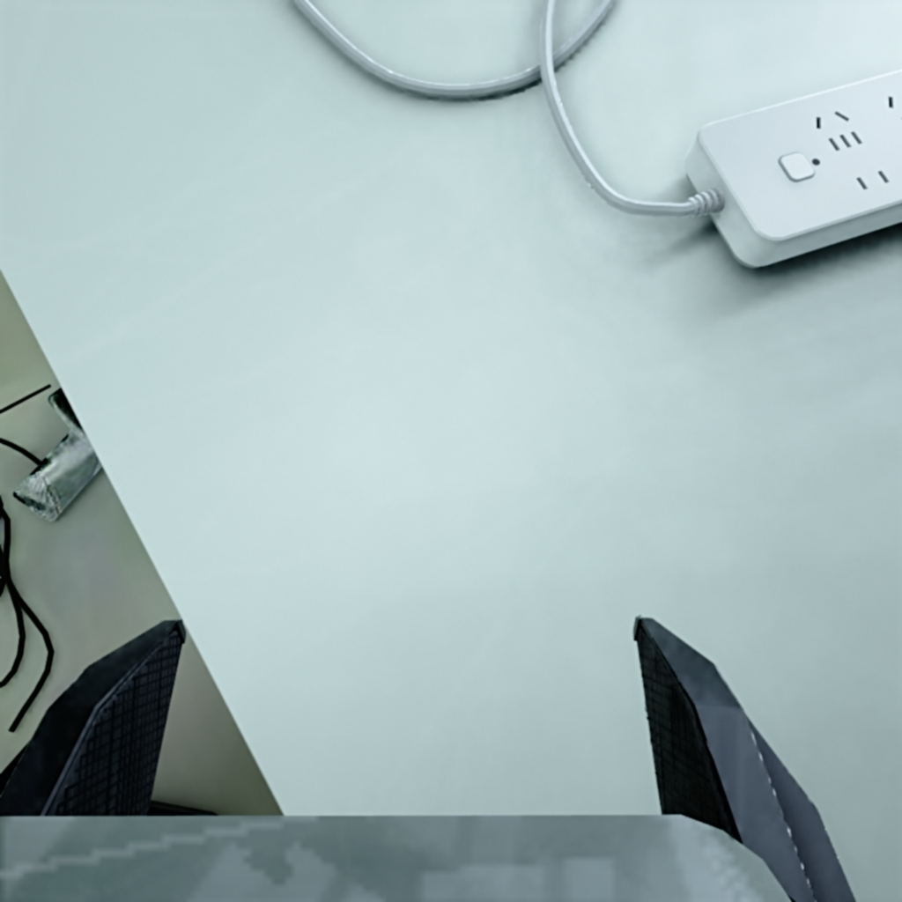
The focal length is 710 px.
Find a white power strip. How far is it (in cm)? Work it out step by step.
Pixel: (802, 146)
Edges: (783, 102), (823, 246)
Apparent size = √((823 − 783)² + (246 − 102)²) = 149 px
Actual size ≈ 7.1 cm
Distance = focal length × actual size / apparent size = 710 × 7.1 / 149 = 33.8 cm
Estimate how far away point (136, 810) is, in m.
0.113
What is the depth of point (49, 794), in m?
0.091
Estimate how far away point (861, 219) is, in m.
0.311
